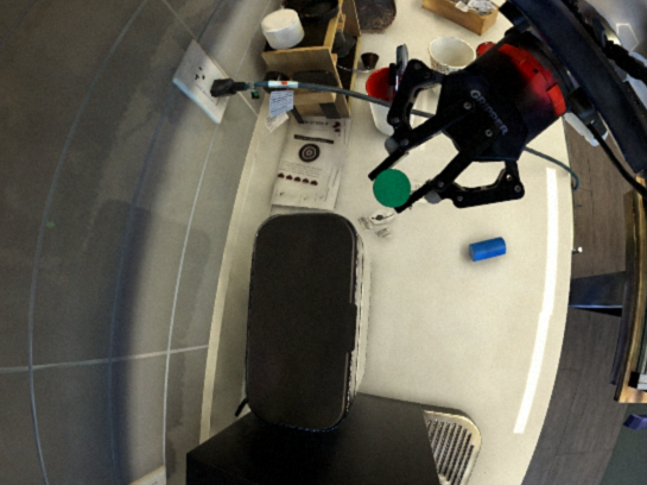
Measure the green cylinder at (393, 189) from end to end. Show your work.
Real span ≈ 3.0 cm
Endpoints: (378, 174), (405, 202)
Span in the image = √((405 - 378)² + (202 - 174)²) = 39 px
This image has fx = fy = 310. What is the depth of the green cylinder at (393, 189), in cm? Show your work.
Distance = focal length × real span / span in the image = 310 × 3.0 / 39 = 23.8 cm
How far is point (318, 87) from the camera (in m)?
0.35
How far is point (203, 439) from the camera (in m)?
0.45
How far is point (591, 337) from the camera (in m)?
1.09
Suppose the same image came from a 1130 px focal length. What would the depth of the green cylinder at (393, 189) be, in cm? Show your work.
Distance = focal length × real span / span in the image = 1130 × 3.0 / 39 = 86.9 cm
